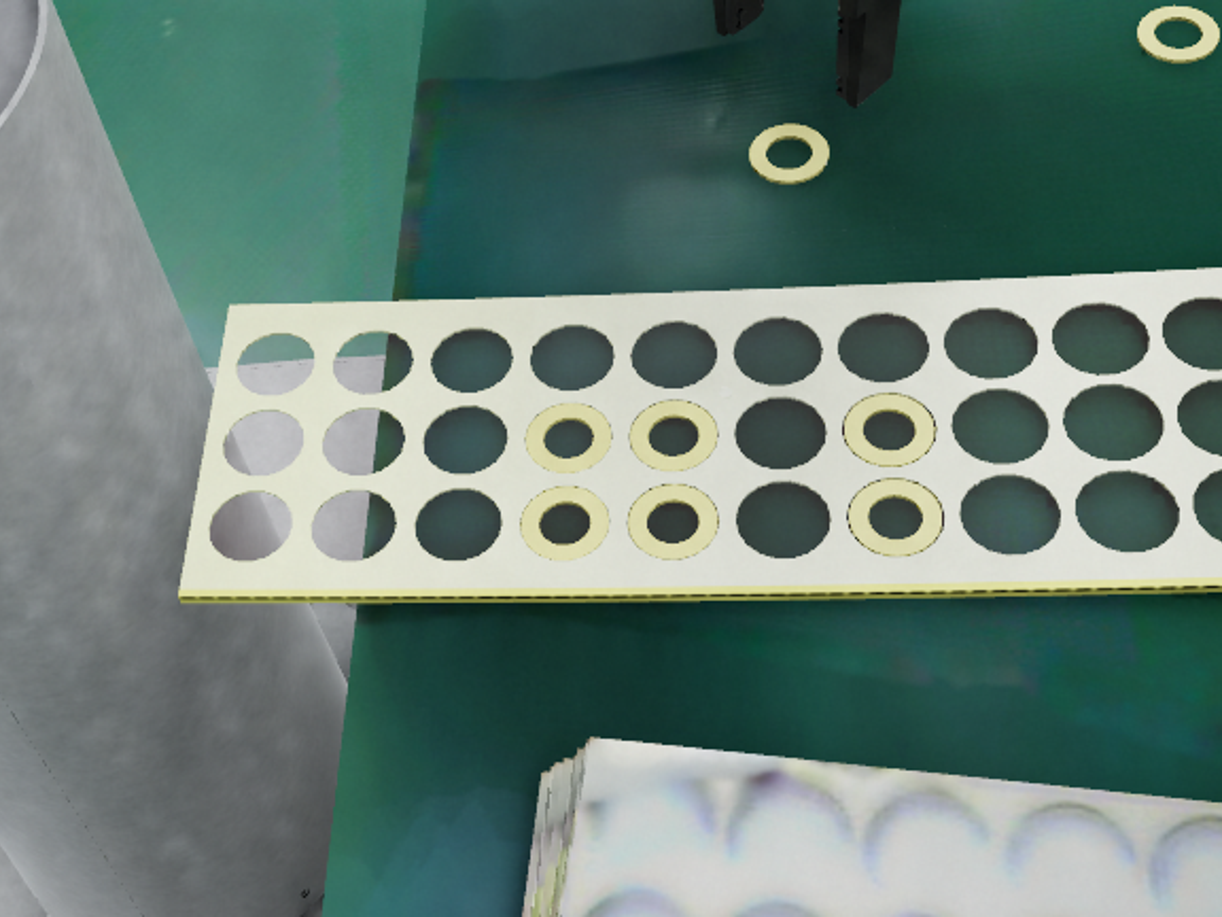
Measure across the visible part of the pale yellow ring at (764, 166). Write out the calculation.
Physical size ~ 2.4 cm
Opposite edges: (748, 154), (828, 154)
Size in pixels = 828 - 748 = 80 px
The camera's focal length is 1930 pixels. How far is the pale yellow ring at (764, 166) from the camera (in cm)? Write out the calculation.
Distance from the camera = focal length * physical size / size in pixels = 1930 * 2.4 / 80 = 57.9 cm
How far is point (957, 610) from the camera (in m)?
0.486
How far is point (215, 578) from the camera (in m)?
0.520
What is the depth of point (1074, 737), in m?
0.462
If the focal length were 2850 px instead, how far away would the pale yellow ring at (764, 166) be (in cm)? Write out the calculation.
Distance from the camera = focal length * physical size / size in pixels = 2850 * 2.4 / 80 = 85.5 cm
